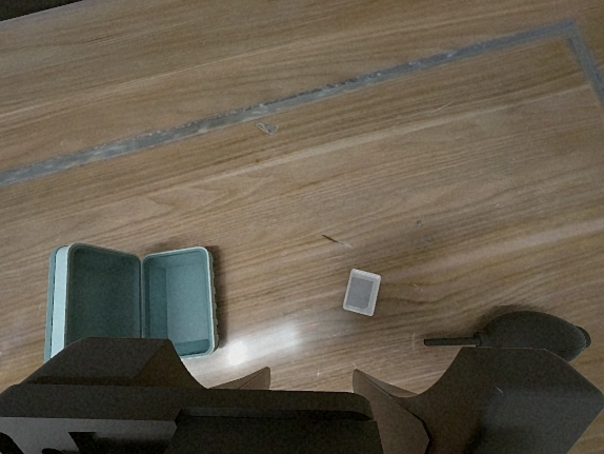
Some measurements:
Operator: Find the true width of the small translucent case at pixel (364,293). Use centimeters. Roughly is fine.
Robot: 4 cm
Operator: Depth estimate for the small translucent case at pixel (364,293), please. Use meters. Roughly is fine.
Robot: 0.26 m
